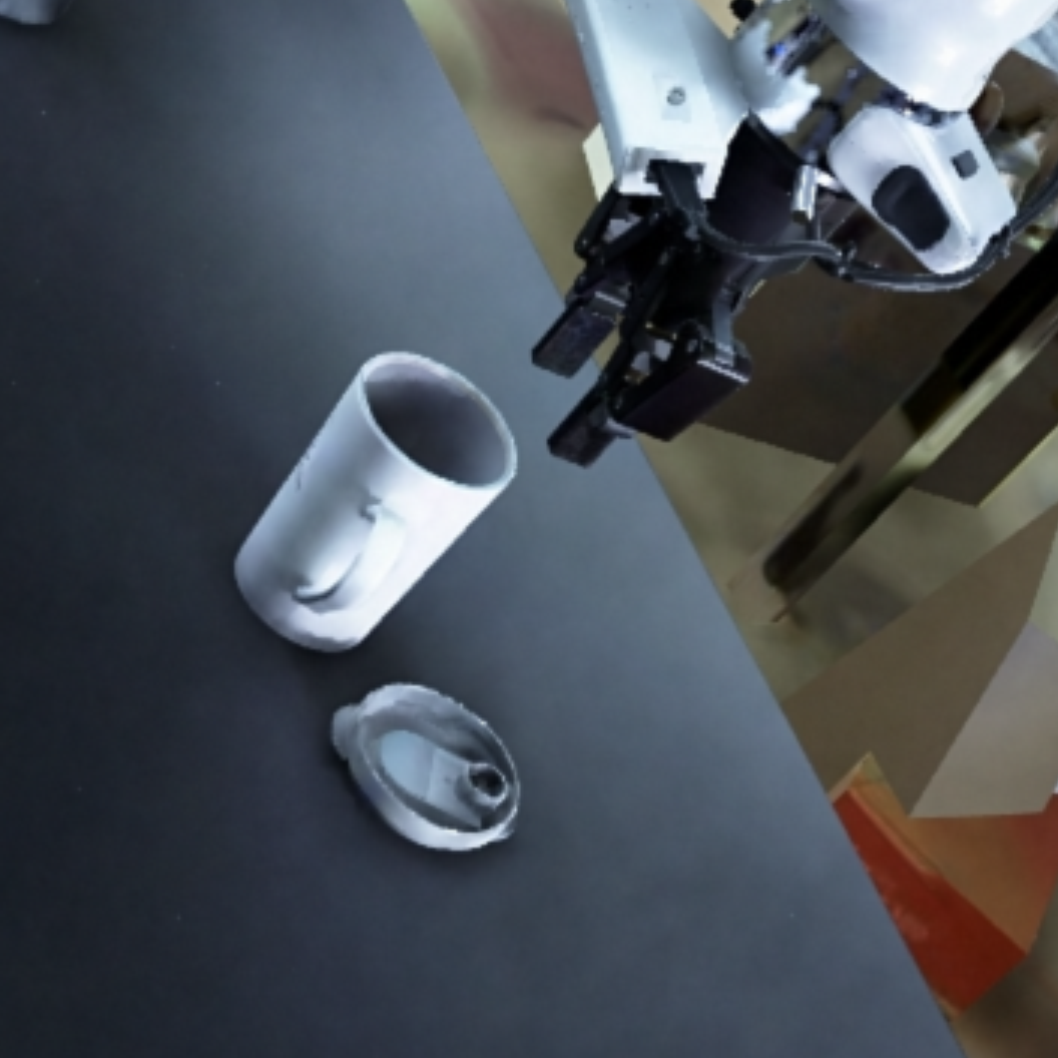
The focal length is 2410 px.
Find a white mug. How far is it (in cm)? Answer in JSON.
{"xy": [320, 542], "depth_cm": 110.0}
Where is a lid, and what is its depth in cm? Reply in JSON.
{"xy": [464, 773], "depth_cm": 111.4}
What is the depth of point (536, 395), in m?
1.42
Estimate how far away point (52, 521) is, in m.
1.09
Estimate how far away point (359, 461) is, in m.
1.08
